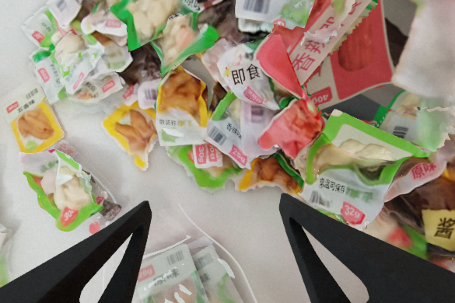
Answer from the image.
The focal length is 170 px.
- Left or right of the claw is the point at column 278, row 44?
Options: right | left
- right
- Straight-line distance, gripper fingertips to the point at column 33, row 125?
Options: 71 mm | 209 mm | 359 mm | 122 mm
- 359 mm
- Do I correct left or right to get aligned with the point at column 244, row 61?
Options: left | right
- right
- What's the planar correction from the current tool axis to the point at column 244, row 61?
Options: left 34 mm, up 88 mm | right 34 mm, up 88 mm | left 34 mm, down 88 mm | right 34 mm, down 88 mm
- right 34 mm, up 88 mm
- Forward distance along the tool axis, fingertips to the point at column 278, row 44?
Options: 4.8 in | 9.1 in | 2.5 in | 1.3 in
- 4.8 in
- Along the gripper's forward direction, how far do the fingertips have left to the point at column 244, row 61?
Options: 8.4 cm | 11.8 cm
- 11.8 cm
